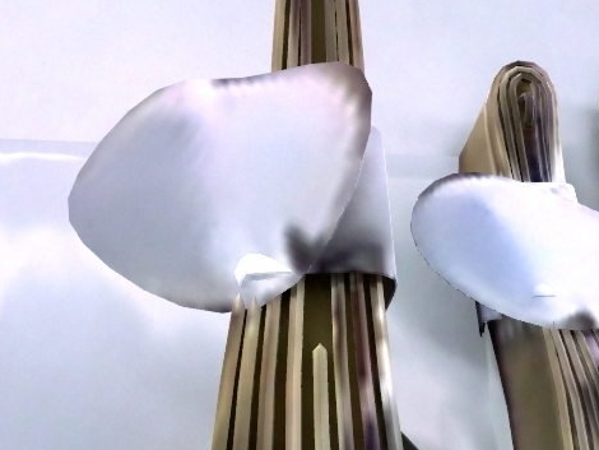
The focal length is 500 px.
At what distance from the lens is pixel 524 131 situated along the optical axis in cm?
19.0

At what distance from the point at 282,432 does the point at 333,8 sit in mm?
105

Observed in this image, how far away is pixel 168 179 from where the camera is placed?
10.3 centimetres

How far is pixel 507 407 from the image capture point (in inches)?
7.20

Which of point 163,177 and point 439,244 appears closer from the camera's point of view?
point 163,177

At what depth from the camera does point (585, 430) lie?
14.0 centimetres

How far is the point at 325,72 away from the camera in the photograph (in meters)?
0.094

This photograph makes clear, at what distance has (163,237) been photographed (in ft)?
0.337

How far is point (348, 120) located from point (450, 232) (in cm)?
8.5

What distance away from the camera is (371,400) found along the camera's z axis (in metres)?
0.090

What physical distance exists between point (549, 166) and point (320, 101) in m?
0.125

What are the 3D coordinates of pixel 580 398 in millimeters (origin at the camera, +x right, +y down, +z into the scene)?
(84, 51, 146)

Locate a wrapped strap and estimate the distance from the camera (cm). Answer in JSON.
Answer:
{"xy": [561, 385], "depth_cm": 14.5}

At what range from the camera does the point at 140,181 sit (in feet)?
0.343

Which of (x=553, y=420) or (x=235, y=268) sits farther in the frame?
(x=553, y=420)

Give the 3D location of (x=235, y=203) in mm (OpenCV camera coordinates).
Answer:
(-13, -4, 100)

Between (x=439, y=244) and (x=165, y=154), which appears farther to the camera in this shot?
(x=439, y=244)
